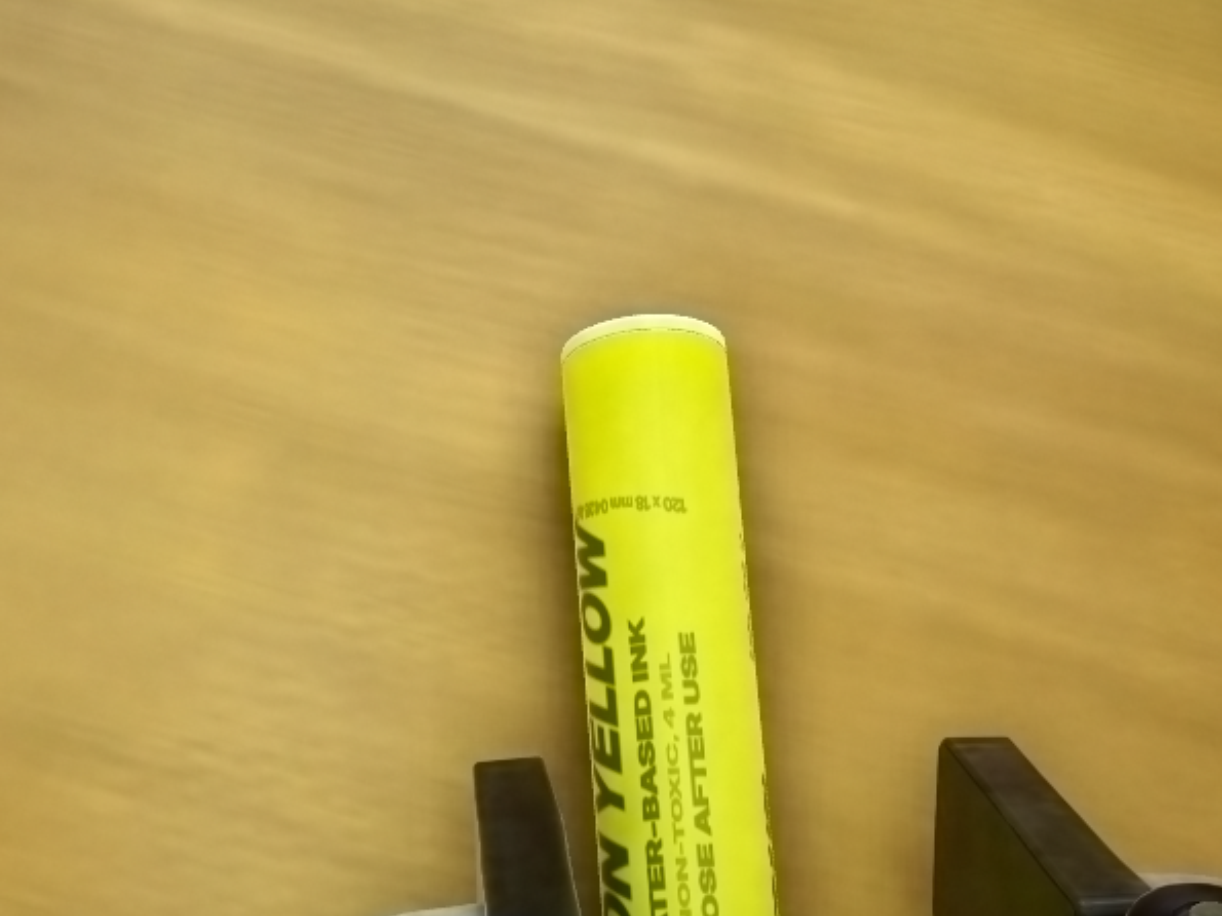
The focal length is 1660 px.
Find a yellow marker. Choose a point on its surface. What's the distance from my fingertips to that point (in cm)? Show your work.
Where the fingertips would meet: at (734, 832), depth ~ 17.0 cm
Yellow marker: at (645, 703), depth ~ 16.4 cm
Ahead = object depth - fingertip depth = 16.4 - 17.0 = -0.6 cm
Right of the fingertips ~ -1.0 cm
Down from the fingertips ~ -1.4 cm
Distance = sqrt(ahead**2 + right**2 + down**2) = sqrt((-0.6)**2 + (-1.0)**2 + (-1.4)**2) = 1.8 cm
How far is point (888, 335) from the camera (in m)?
0.199
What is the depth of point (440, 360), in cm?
19.4
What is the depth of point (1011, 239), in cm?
20.5
